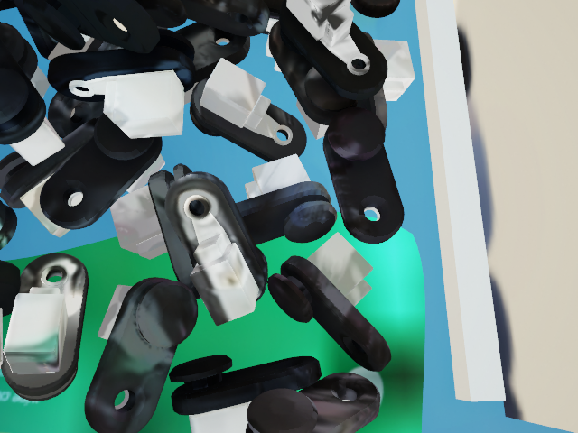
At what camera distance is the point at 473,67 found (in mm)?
202

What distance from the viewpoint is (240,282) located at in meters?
0.153

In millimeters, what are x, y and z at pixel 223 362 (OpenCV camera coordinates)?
(-22, 50, 163)

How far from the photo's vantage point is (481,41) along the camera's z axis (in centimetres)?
19.5

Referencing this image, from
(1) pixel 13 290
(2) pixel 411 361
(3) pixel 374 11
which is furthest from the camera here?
(3) pixel 374 11

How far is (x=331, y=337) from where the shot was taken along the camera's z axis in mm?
188

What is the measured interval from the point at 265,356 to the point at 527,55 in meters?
0.142

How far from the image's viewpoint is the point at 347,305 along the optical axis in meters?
0.169

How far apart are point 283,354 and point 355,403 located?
0.035 metres

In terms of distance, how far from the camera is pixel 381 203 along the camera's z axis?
182mm

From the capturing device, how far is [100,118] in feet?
0.578

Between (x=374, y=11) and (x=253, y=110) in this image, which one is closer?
(x=253, y=110)

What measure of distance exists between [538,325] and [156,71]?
0.152 metres

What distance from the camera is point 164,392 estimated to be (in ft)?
0.582

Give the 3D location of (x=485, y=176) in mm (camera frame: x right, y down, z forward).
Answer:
(78, -16, 191)

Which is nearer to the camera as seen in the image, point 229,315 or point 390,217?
point 229,315

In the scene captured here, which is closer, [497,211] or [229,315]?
[229,315]

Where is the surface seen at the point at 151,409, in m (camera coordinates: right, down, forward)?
(-0.046, 0.064, 0.159)

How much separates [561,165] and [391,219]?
0.059 metres

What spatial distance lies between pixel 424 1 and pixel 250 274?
0.155m

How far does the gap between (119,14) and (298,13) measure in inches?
2.72

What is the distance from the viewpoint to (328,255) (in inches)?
7.11

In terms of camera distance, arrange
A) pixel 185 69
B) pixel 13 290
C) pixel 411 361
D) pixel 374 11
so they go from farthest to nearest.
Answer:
pixel 374 11 → pixel 411 361 → pixel 185 69 → pixel 13 290
